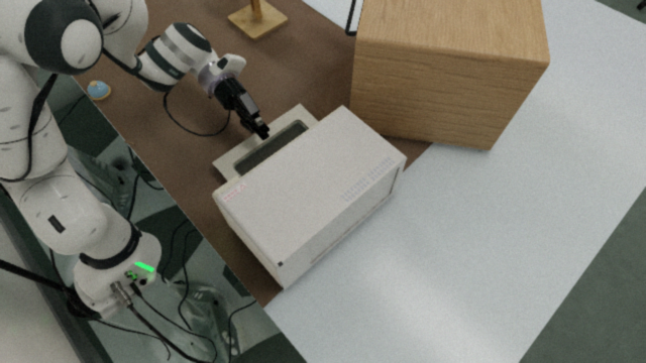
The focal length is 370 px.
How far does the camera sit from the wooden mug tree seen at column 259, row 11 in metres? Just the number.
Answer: 1.28
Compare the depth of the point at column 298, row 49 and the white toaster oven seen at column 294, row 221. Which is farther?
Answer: point at column 298, row 49
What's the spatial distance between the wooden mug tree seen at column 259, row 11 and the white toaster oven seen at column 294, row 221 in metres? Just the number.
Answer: 0.89
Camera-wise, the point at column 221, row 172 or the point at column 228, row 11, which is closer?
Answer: point at column 221, row 172
